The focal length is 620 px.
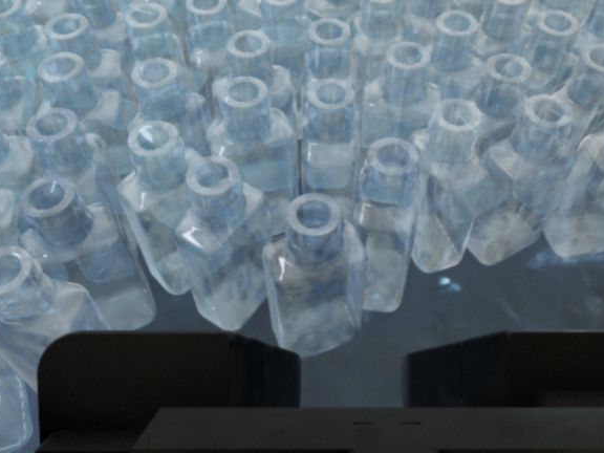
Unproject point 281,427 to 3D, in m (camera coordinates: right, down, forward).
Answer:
(-0.002, 0.020, 0.062)

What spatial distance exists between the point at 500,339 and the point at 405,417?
1.41 inches

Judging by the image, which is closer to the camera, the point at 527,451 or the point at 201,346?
the point at 527,451

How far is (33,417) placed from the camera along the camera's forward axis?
24.5 centimetres

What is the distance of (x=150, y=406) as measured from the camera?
9.4 cm

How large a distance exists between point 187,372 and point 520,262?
220 mm

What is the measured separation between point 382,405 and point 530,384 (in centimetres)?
15.9

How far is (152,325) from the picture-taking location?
26.7 cm

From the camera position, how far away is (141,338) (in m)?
0.09

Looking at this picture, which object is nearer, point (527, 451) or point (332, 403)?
point (527, 451)

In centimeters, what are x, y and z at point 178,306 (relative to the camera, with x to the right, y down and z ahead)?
(-5.3, 3.5, 27.2)

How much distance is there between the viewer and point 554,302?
0.27 meters

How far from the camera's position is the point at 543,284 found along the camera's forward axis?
0.27m

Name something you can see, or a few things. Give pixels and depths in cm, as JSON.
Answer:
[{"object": "clear bottle", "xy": [310, 323], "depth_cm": 22.9}]

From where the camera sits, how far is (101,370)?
94 millimetres

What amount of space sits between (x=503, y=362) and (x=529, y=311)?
18.6 centimetres

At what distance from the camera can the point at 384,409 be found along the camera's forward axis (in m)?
0.07

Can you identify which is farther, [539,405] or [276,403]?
[276,403]
